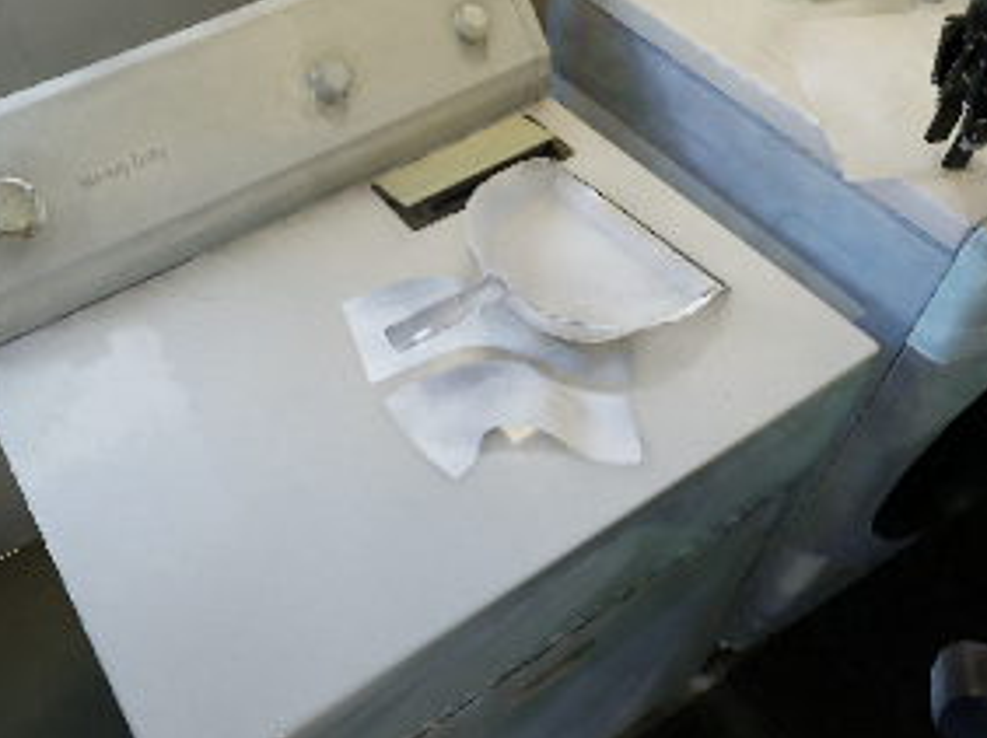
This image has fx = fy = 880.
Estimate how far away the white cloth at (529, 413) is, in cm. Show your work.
True size ≈ 21.4 cm
Endpoints: (395, 422), (629, 407)
Size in the image = √((629 − 395)² + (422 − 407)²) = 234 px
Depth = focal length × true size ÷ size in the image = 880 × 21.4 ÷ 234 = 80.5 cm
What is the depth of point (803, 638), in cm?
162.7
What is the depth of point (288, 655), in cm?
68.1
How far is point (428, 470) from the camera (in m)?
0.772
